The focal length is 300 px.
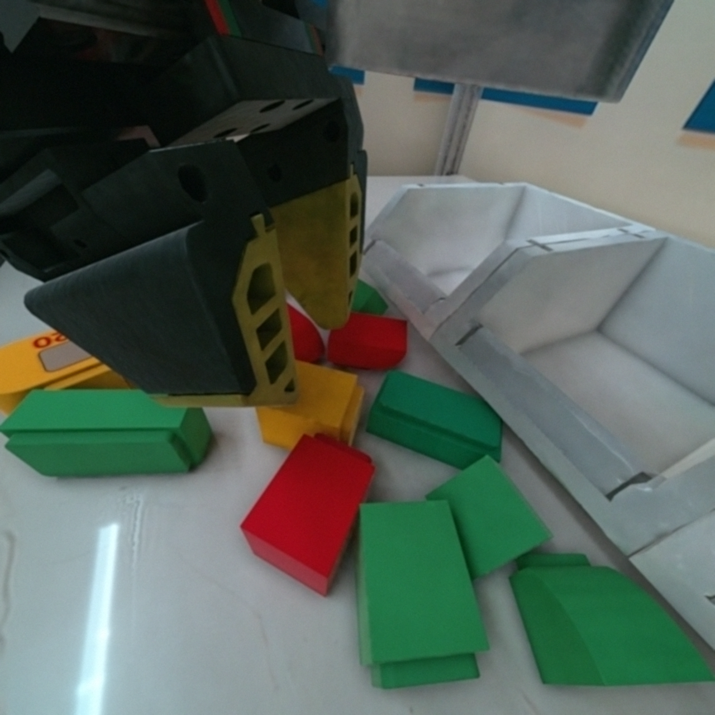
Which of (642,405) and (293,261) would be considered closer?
(293,261)

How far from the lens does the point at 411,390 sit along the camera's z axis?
0.155 meters

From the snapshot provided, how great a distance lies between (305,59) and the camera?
0.073 meters

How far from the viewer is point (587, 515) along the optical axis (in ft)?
0.458

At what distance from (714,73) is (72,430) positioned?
67.7 centimetres

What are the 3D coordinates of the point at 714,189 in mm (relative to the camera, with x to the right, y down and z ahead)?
(439, -207, 367)

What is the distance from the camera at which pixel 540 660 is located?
9.9 cm

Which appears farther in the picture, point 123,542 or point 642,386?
point 642,386

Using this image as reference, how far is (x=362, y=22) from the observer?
0.038 m

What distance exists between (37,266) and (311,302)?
0.087m

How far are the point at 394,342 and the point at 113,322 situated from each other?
140 mm

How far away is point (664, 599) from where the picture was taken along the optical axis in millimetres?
118

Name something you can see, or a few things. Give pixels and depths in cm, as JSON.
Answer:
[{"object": "white bin", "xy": [428, 257], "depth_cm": 28.3}, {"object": "rounded green toy brick", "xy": [605, 611], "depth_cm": 9.0}, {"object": "red toy brick", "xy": [283, 518], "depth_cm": 9.7}, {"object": "white container", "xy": [603, 357], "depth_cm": 22.5}]

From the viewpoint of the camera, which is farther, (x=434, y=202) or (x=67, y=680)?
(x=434, y=202)

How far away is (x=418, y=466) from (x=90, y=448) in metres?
0.140

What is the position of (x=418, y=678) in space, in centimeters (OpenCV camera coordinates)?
(1.5, 8.1, 7.6)

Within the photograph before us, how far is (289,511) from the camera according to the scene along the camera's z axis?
0.099 m

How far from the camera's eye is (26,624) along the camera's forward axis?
9.7cm
